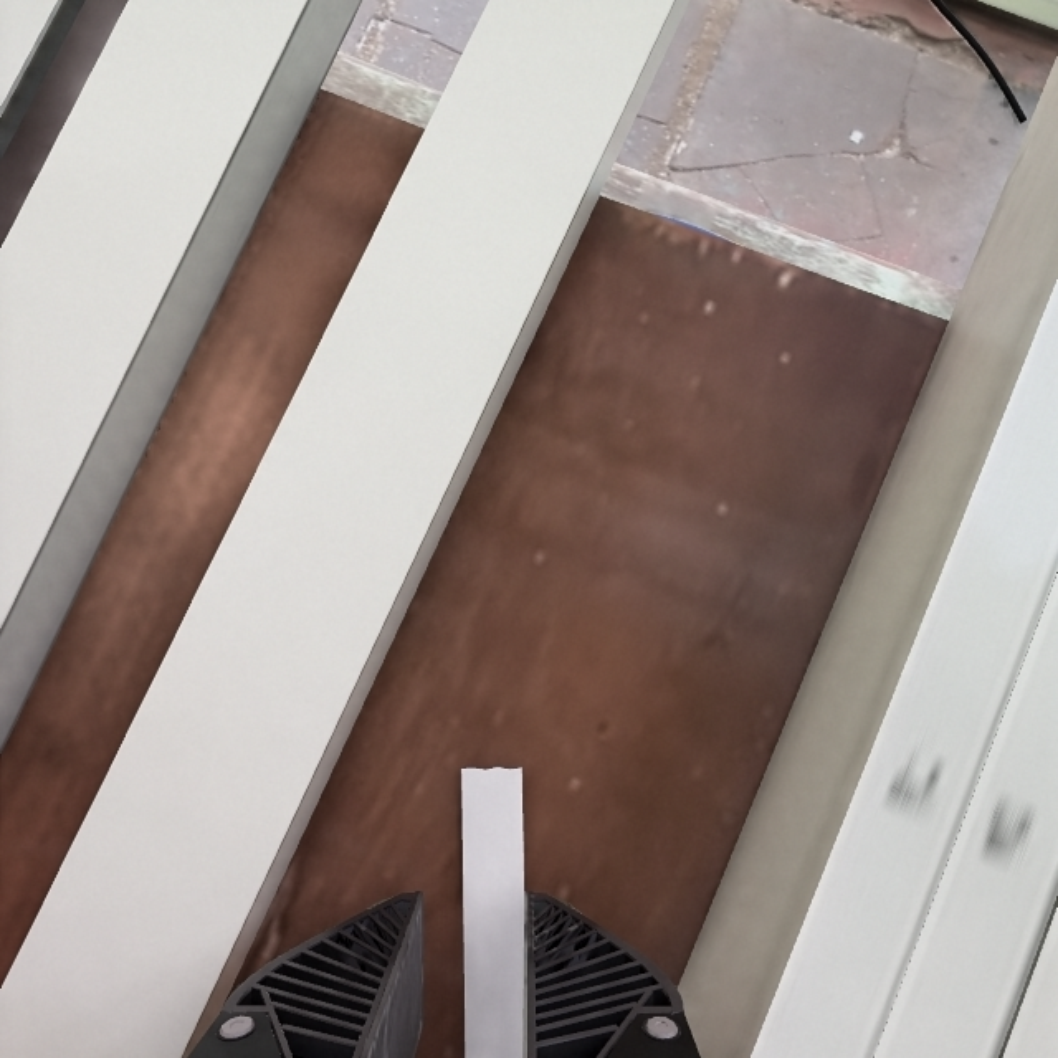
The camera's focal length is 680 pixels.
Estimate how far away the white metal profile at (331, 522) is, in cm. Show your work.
Actual size: about 4.3 cm
Edges: (250, 482), (426, 569)
Apparent size = sqrt((426 - 250)^2 + (569 - 482)^2) = 196 px
Depth = focal length * actual size / apparent size = 680 * 4.3 / 196 = 14.9 cm
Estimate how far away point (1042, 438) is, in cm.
12.5
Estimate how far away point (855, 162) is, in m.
1.32
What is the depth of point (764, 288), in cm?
17.1
